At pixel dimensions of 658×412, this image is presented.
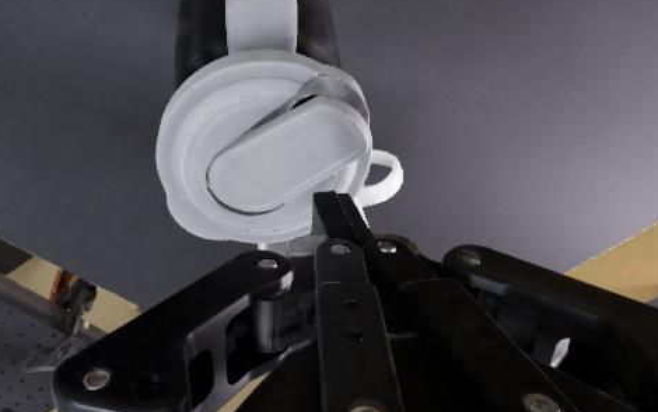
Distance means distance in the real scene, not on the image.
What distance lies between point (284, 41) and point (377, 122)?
0.285m

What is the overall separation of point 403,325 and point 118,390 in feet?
0.186

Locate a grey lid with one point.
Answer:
(298, 131)

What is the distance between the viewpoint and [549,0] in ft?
1.424

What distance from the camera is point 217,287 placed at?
0.107 meters

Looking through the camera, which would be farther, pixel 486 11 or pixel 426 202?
pixel 426 202

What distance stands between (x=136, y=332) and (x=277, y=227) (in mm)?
137

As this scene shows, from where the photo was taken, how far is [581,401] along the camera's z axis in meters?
0.088

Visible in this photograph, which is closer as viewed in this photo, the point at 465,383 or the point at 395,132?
the point at 465,383

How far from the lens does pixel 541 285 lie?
0.116 m

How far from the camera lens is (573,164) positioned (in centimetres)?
54.3

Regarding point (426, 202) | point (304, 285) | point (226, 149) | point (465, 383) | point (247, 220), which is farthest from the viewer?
point (426, 202)

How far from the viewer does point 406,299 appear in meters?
0.106

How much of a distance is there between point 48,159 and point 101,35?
13.4 centimetres

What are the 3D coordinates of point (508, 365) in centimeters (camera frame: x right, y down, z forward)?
(2.8, 2.5, 8.6)

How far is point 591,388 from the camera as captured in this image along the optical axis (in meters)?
0.092

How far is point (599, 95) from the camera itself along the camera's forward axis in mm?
497

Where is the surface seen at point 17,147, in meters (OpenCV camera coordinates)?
(-0.282, -0.053, 0.440)
